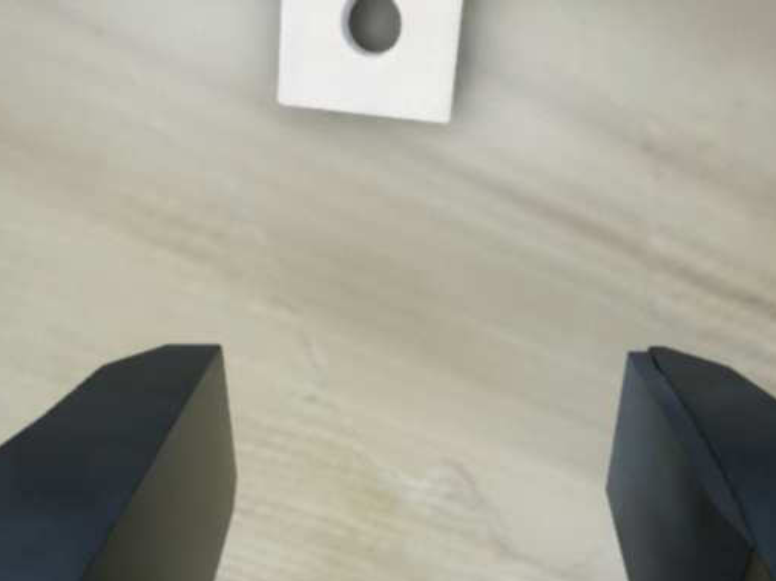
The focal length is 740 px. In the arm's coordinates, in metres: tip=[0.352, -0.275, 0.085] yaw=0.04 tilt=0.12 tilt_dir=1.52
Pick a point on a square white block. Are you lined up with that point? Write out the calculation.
Square white block: pixel (307, 55)
Where the gripper would land: (420, 265)
Error right in the image ≈ -0.019 m
Error up in the image ≈ 0.042 m
Image right, in the arm's axes = (cos(yaw), sin(yaw)) = (cos(0.04), sin(0.04)) = (0.999, 0.040)
Image up, in the arm's axes = (-sin(yaw), cos(yaw)) = (-0.040, 0.999)
Move = error right · image right + error up · image up = -0.019 · (0.999, 0.040) + 0.042 · (-0.040, 0.999) = (-0.021, 0.041) m
New position = tip + move = (0.352, -0.275) + (-0.021, 0.041) = (0.331, -0.234) m
Distance to move = √((-0.021)² + 0.041²) = 0.046 m
Lined up (within 0.02 m)? 0.046 ≥ 0.02, so no
